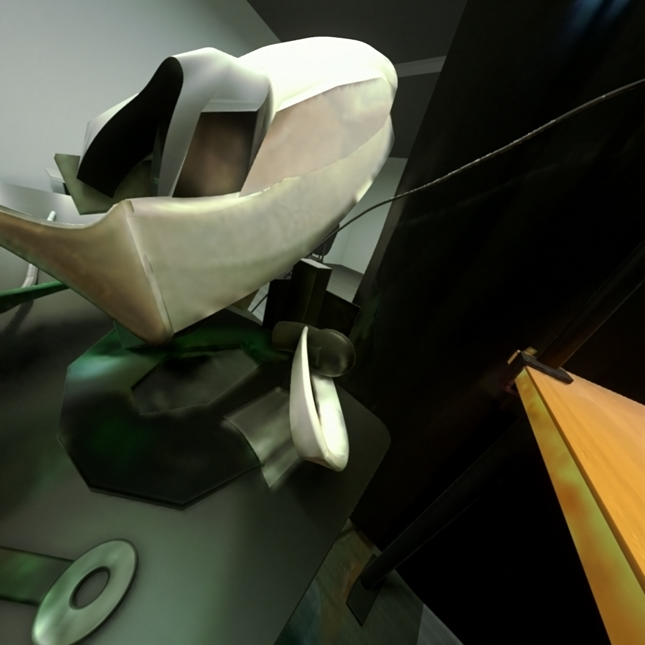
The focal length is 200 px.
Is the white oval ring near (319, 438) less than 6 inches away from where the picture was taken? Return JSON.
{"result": true}
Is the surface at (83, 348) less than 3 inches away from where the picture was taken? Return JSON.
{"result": false}
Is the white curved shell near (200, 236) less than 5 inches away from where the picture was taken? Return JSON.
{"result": true}
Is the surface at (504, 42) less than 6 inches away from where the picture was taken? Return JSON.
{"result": false}
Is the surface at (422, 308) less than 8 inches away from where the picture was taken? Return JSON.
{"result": false}
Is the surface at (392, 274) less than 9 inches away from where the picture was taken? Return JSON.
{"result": false}
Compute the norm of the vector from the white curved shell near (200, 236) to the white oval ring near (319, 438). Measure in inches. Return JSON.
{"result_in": 3.0}
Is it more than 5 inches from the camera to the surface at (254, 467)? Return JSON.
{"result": false}
